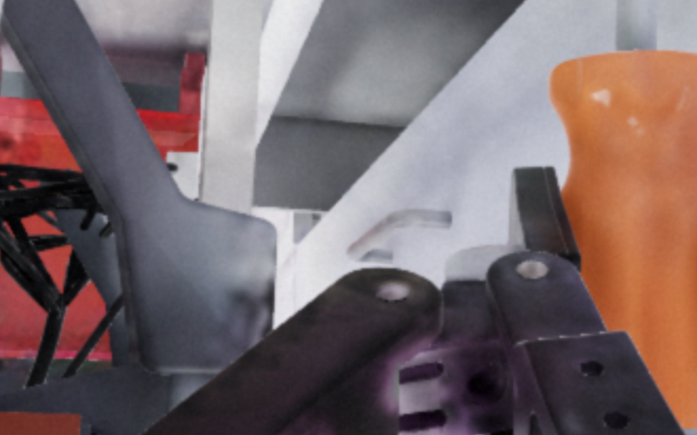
Check whether the distance from the camera to the point at [358, 155] exceeds 40cm. (yes/no)
Answer: Yes.
What is the depth value of the point at [543, 324] in cm? Tell me briefly.
Answer: From the lens, the point at [543, 324] is about 11.2cm away.
So how far away from us is the point at [575, 45] in this picture in cm? Tell me briefly.
Answer: The z-distance from the camera to the point at [575, 45] is 30.3cm.
Let me know the depth of the point at [313, 36]. (in cm) Tell me briefly.
Answer: Seen from the camera, the point at [313, 36] lies at a depth of 66.3cm.
is the camera less than 19cm away from the point at [463, 91]
(yes/no)
Answer: No.
farther from camera: the point at [151, 398] than the point at [334, 349]? (yes/no)
Answer: Yes.
Please compute the straight-line distance between the point at [151, 398] and the point at [334, 349]. (in cm) Tell me briefly.
Answer: As the crow flies, the point at [151, 398] to the point at [334, 349] is 22.7cm.
